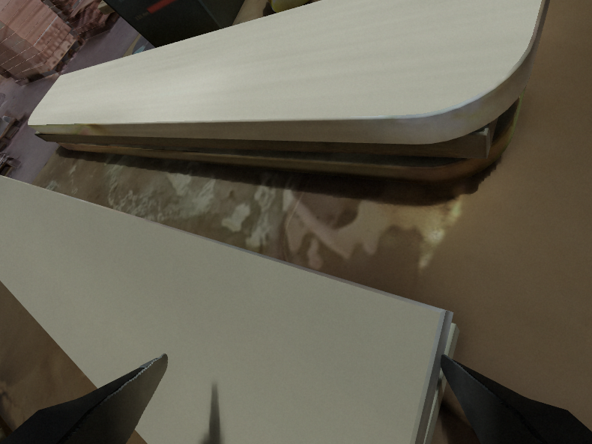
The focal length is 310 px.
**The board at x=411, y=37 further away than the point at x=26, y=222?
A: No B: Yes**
A

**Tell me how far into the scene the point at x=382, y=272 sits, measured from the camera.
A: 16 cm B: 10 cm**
A

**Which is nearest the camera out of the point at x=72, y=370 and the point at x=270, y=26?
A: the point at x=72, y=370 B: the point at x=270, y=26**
B

